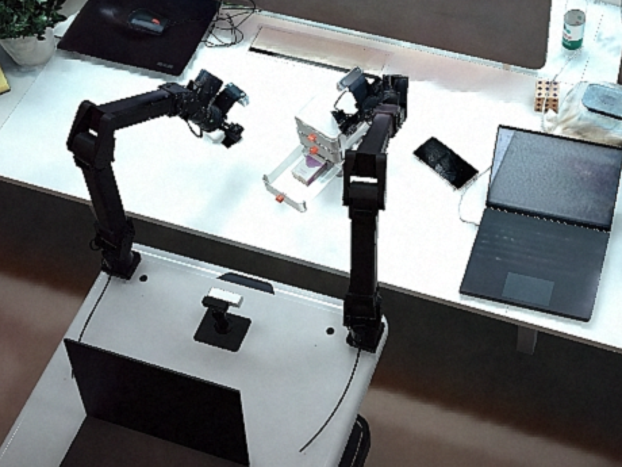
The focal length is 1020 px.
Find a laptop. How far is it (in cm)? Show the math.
Pixel: (561, 284)
Edges: (524, 308), (562, 136)
Size in the image = √((562 - 524)² + (308 - 136)²) = 176 px
True size ≈ 41.2 cm
Distance from the camera = focal length · true size / size in the image = 1020 · 41.2 / 176 = 238.8 cm
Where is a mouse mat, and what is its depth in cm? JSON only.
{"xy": [111, 15], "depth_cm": 284.8}
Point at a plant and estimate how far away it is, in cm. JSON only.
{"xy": [27, 26], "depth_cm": 264.8}
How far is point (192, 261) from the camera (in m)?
2.409
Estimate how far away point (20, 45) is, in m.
2.687
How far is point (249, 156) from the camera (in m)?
2.578
